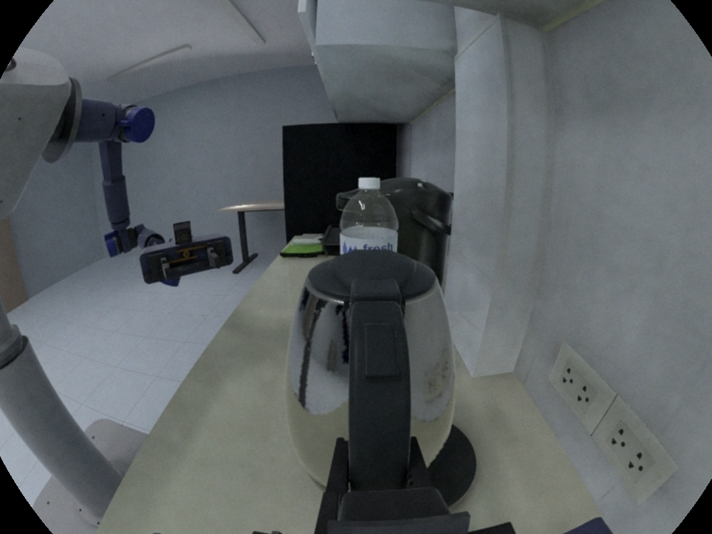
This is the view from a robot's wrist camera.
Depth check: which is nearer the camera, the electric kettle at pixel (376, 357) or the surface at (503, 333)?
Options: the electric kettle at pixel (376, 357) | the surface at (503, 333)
the electric kettle at pixel (376, 357)
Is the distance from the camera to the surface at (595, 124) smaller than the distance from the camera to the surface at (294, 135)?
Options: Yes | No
Yes
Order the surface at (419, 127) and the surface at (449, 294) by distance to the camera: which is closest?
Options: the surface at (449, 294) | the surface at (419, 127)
the surface at (449, 294)
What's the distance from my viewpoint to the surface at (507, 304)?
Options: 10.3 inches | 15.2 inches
15.2 inches
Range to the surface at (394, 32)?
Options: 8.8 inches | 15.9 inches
15.9 inches
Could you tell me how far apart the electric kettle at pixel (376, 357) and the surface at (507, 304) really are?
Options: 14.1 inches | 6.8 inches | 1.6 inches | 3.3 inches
14.1 inches
